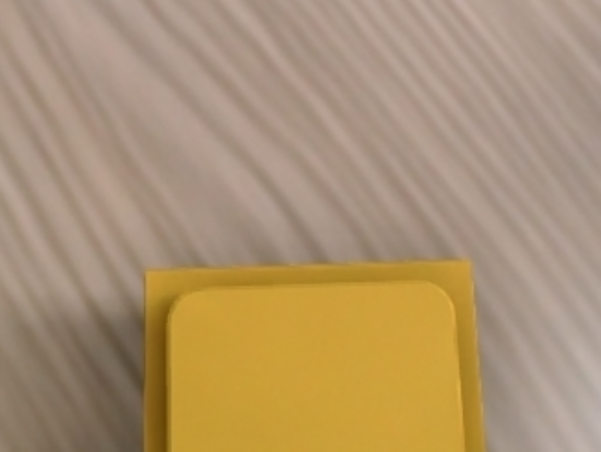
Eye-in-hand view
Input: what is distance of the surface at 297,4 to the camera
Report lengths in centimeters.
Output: It's about 14.8 centimeters away.
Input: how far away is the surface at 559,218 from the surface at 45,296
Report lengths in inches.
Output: About 2.6 inches apart.
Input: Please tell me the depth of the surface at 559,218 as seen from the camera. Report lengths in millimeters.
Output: About 142 millimeters.
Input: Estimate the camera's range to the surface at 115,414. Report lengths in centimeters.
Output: The surface at 115,414 sits about 13.7 centimeters away.
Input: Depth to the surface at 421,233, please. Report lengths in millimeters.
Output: 141 millimeters or so.
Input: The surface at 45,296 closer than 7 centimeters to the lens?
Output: No
